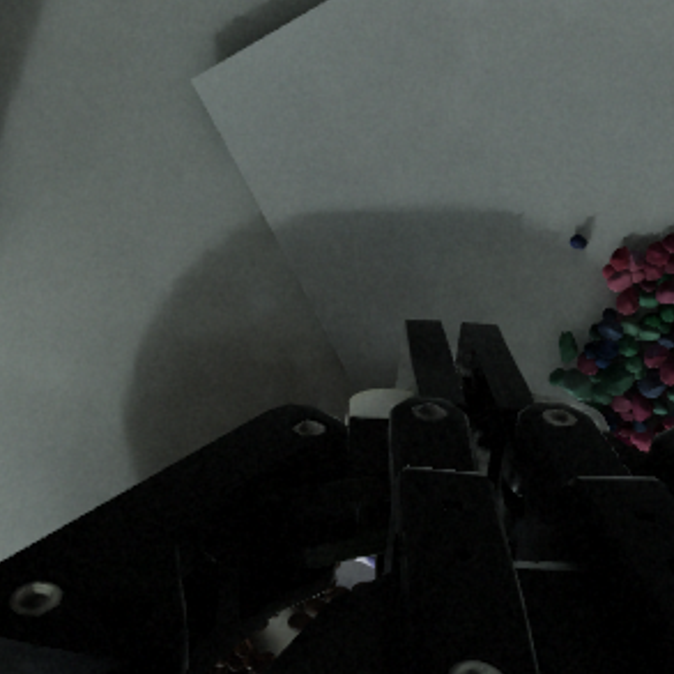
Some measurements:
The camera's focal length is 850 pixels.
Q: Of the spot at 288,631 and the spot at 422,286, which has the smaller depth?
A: the spot at 422,286
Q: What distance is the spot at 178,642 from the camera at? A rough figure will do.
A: 8 centimetres
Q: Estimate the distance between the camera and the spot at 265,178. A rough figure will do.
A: 22 centimetres
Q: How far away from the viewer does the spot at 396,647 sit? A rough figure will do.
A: 9 centimetres
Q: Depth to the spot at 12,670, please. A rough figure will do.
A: 8 centimetres
